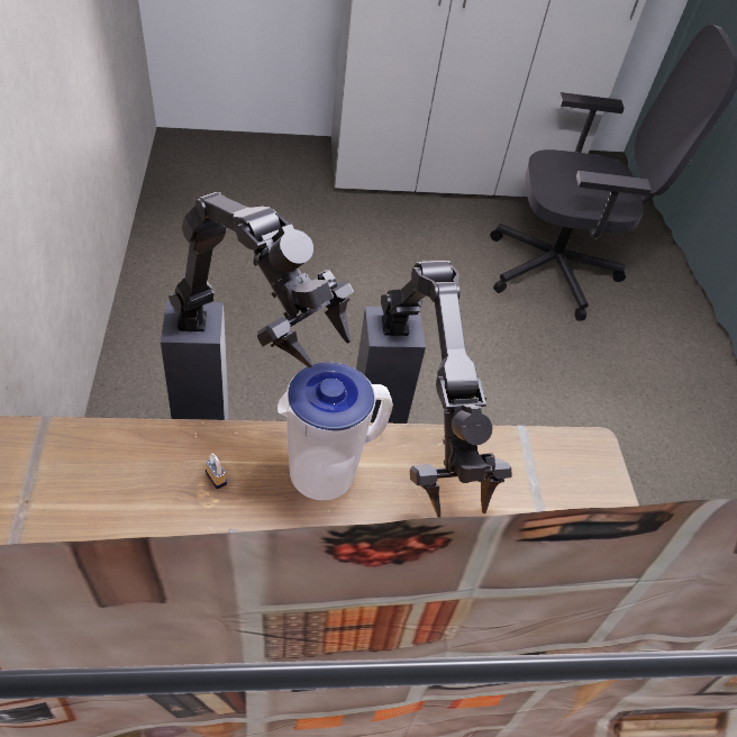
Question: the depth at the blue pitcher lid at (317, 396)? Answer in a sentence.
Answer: I'd say 1.35 m.

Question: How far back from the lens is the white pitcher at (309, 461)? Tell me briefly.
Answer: Estimated at 1.40 m.

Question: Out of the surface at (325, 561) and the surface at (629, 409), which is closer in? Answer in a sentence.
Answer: It's the surface at (325, 561).

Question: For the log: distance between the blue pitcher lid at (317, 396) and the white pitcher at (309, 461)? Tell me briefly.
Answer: About 0.14 m.

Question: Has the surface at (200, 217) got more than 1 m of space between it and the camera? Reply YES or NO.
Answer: YES

